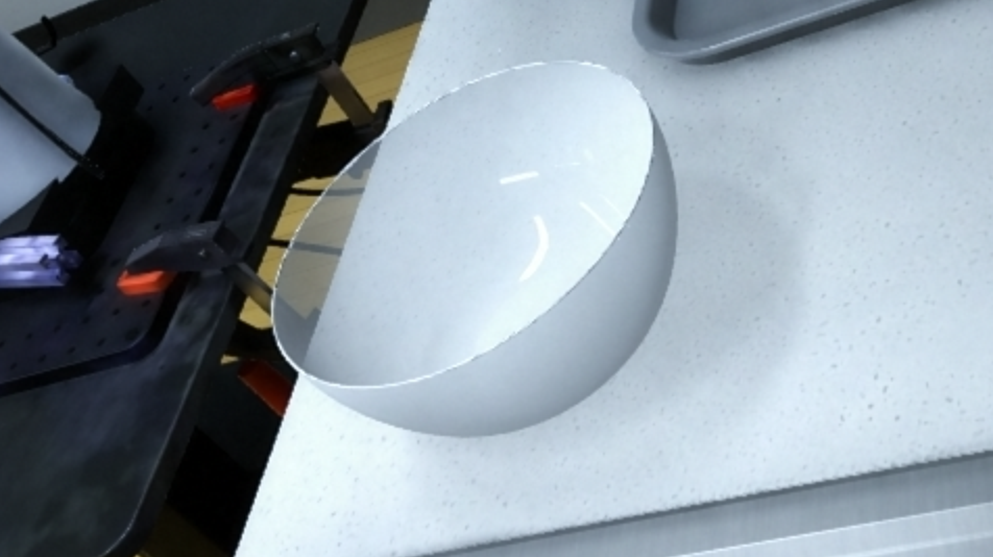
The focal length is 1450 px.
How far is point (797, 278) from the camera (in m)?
0.66
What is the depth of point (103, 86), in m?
1.04
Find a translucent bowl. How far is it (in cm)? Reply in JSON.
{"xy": [466, 255], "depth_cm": 75.3}
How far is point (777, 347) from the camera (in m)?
0.64
